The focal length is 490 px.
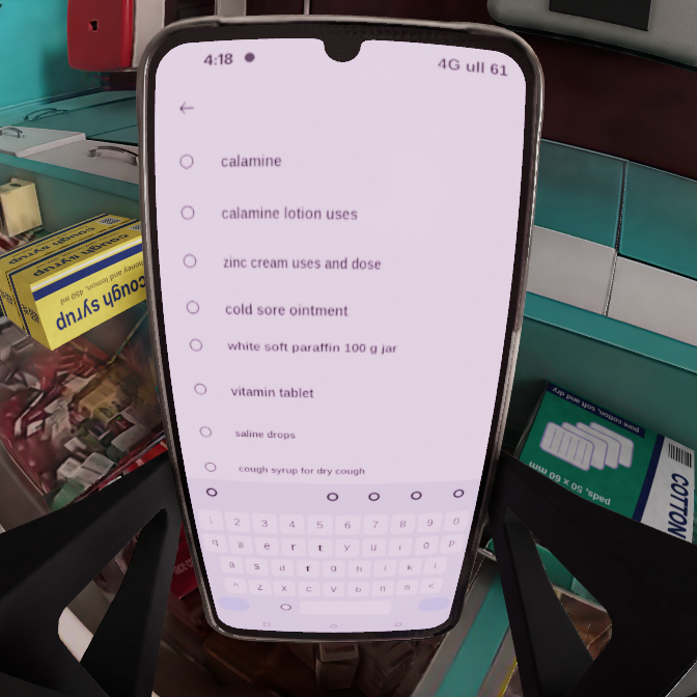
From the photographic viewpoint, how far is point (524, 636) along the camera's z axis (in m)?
0.09

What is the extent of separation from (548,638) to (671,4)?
1.00 m

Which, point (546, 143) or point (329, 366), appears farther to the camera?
point (546, 143)

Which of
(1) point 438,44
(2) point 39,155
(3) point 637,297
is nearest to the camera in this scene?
(1) point 438,44

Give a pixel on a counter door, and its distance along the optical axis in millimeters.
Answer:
(671, 221), 577 millimeters

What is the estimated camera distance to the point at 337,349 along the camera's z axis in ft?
0.32

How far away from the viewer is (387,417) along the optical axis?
0.10 metres

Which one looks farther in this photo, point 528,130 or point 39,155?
point 39,155

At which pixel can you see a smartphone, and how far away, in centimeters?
(314, 461), 10.7 centimeters

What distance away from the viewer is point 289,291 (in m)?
0.09

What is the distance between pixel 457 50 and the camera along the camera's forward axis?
75 millimetres

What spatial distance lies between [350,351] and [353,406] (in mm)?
13

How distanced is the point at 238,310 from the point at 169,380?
2.2 cm

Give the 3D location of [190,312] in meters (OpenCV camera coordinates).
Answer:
(-0.031, -0.007, 0.093)

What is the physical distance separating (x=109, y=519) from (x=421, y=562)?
0.08 meters

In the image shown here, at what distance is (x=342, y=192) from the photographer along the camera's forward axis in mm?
85

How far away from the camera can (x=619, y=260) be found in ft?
1.47

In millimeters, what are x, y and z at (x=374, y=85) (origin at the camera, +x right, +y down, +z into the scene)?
(5, -46, 78)

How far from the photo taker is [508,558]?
0.330 feet
